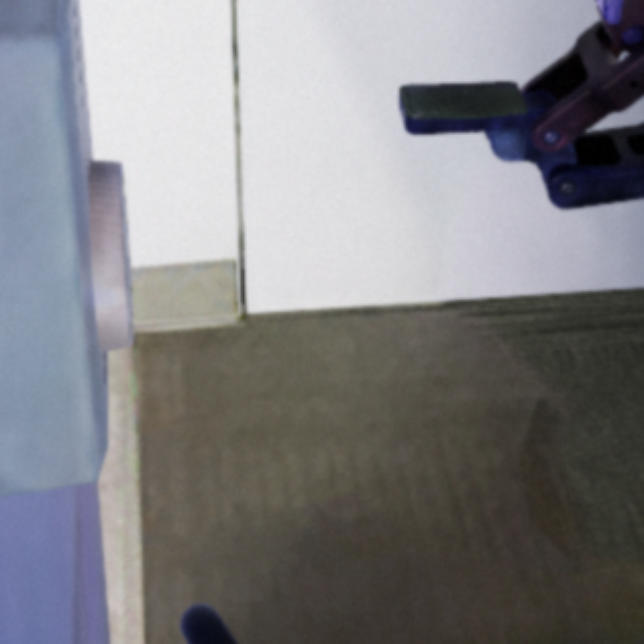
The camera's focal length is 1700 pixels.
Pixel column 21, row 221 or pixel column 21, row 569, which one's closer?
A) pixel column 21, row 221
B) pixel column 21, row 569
A)

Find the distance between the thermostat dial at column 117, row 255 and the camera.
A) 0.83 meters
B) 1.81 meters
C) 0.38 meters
C)

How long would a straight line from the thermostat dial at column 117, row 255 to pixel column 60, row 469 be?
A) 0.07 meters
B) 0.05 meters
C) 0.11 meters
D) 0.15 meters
B)

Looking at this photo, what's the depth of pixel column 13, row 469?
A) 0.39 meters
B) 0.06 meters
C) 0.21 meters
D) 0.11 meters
A)

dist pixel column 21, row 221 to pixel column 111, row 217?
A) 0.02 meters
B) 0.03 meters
B)

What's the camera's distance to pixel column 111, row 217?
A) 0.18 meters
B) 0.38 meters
B)

